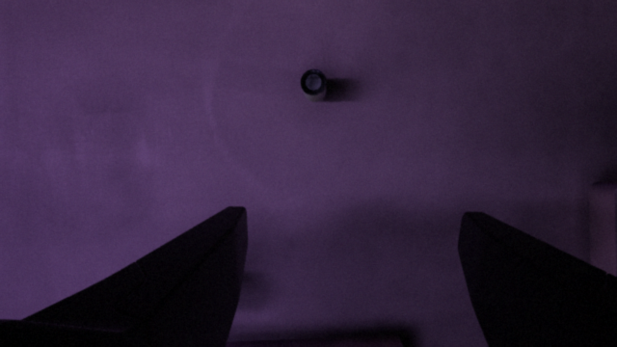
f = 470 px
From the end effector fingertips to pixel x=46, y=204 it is 11 centimetres.
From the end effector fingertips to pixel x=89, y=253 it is 10 centimetres.
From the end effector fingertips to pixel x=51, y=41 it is 12 centimetres.
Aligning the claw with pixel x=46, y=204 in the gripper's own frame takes 10 centimetres left and 2 centimetres down.
